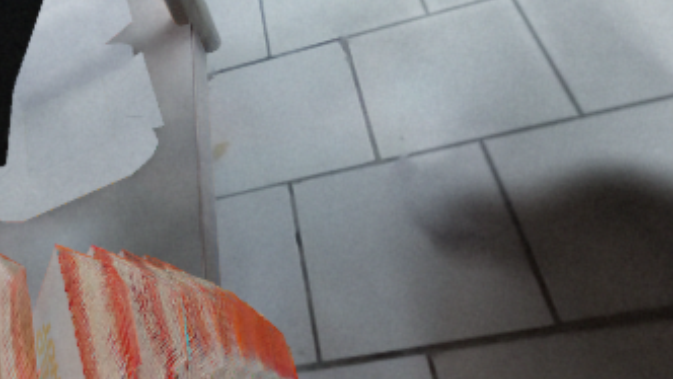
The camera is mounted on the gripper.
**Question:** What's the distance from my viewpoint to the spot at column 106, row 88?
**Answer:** 450 mm

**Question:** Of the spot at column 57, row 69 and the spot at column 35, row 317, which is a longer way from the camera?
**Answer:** the spot at column 57, row 69

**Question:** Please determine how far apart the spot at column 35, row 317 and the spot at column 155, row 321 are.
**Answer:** 85 mm

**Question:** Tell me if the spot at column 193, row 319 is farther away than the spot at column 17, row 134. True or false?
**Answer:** false

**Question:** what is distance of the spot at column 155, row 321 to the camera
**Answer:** 189 mm

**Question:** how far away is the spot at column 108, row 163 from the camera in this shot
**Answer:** 402 mm

